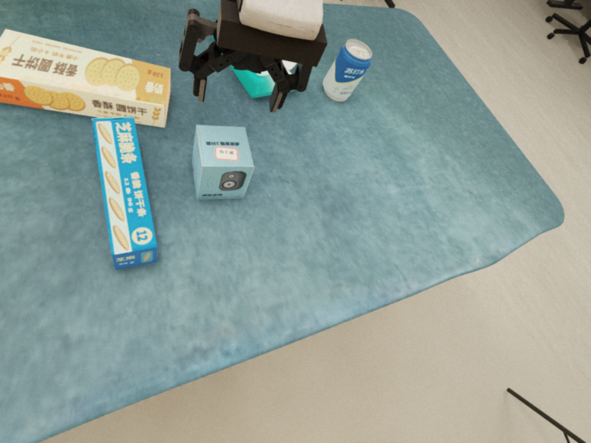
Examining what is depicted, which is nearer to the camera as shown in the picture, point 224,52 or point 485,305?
point 224,52

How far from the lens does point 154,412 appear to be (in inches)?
39.72

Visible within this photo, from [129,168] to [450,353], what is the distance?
1378 millimetres

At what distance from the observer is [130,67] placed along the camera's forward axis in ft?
1.795

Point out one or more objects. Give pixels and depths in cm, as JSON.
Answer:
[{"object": "small light blue box", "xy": [229, 148], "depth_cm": 49.0}, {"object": "blue biscuit box", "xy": [137, 242], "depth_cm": 42.5}]

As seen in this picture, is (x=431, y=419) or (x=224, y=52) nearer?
(x=224, y=52)

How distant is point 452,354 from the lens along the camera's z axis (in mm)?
1404

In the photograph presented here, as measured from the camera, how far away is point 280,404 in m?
1.123

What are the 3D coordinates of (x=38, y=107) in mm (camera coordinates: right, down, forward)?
(-371, -166, 517)

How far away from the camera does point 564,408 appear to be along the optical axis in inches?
57.00

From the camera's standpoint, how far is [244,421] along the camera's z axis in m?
1.068

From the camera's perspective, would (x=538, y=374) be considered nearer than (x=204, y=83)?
No

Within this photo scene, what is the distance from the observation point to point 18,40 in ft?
1.659

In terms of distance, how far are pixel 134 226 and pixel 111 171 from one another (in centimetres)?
8.4

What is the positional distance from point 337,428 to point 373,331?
0.355 meters

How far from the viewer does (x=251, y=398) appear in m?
1.104

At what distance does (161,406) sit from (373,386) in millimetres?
689

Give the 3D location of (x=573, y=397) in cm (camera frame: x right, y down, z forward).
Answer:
(115.6, 73.1, 148.9)
